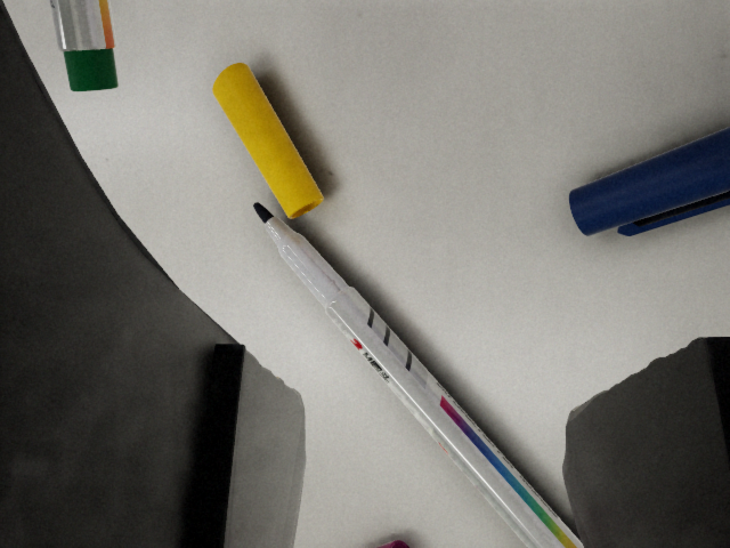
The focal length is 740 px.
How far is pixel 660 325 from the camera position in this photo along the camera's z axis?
16.5cm

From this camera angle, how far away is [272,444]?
0.249 feet

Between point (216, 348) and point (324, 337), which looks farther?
point (324, 337)

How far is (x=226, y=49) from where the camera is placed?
0.206 metres

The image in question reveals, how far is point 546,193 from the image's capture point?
0.171m

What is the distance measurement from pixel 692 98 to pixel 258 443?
12.4 centimetres

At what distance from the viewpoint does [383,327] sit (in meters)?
0.194

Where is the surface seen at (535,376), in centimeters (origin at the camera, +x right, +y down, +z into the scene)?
(4.2, 2.5, 18.3)

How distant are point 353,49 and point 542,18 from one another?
0.159 ft

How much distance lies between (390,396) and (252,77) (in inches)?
3.69

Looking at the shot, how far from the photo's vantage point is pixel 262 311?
22.2 cm

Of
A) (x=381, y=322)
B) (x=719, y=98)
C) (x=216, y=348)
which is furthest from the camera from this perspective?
(x=381, y=322)

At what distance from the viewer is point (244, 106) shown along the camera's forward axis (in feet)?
0.633

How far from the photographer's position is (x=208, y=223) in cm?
22.5

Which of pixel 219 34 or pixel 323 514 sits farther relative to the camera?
pixel 323 514

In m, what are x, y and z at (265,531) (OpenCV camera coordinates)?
(-0.010, 0.025, 0.073)

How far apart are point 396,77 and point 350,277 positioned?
55 mm

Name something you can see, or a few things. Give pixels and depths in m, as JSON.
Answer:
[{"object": "yellow pen cap", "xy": [240, 79], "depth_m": 0.193}, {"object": "white pen", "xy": [380, 351], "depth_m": 0.191}, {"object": "blue pen cap", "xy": [629, 192], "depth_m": 0.151}]
